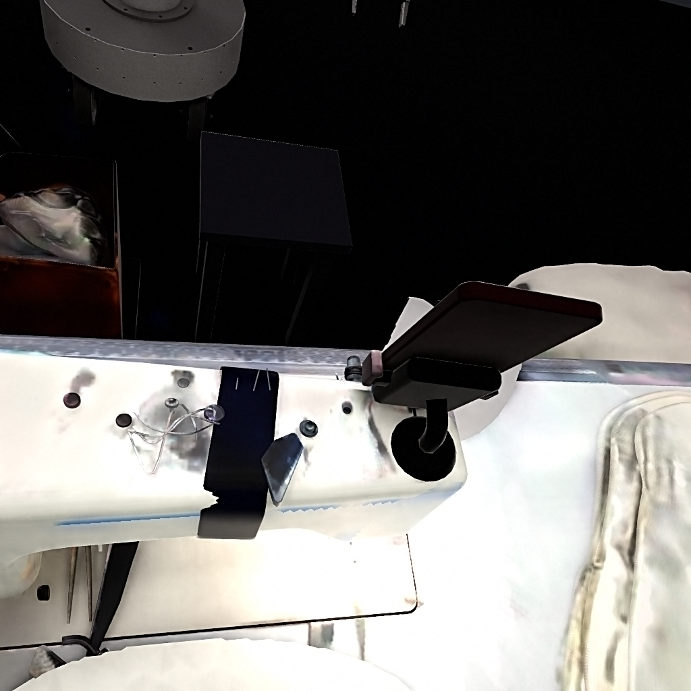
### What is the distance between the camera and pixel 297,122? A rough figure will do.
206 centimeters.

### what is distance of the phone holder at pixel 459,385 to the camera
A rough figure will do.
36 centimeters.

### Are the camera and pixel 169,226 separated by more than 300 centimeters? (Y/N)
N.

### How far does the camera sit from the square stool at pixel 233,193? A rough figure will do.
121 centimeters.

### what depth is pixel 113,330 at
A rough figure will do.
104 centimeters.

